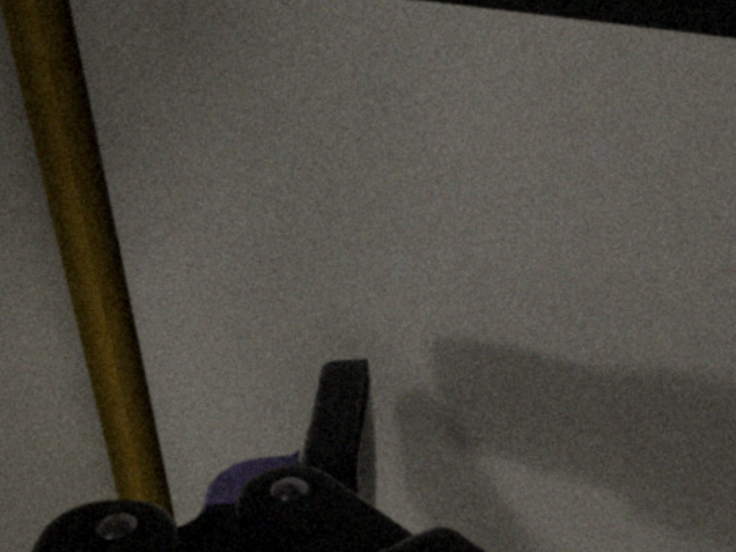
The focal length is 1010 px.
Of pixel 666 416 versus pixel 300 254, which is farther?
pixel 300 254

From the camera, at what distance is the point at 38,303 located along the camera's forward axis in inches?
8.26

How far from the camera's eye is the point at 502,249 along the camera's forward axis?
150mm

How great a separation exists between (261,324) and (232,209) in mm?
23

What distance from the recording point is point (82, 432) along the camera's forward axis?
226mm

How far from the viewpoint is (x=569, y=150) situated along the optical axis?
13.6 cm

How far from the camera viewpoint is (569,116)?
0.439 feet

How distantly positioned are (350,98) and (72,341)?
9.5 centimetres

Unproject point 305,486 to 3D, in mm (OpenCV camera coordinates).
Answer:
(-7, 24, 114)

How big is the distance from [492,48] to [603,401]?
56 mm

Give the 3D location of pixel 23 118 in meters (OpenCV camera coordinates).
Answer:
(-0.064, -0.029, 0.190)

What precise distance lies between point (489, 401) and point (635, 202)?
0.046m

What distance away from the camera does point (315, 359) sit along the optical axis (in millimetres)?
183

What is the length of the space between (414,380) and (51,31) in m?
0.087

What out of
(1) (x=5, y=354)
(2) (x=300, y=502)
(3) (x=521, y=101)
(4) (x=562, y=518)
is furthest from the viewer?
(1) (x=5, y=354)

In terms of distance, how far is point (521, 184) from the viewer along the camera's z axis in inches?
5.62

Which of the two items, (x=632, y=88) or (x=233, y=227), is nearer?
(x=632, y=88)

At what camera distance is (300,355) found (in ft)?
0.607

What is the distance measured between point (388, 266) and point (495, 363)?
0.023 metres

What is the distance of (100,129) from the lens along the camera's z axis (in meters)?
0.186

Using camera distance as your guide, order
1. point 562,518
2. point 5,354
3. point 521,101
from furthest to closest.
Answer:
point 5,354
point 562,518
point 521,101

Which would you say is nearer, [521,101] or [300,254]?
[521,101]

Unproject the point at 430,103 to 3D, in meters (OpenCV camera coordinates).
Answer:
(0.009, -0.025, 0.145)
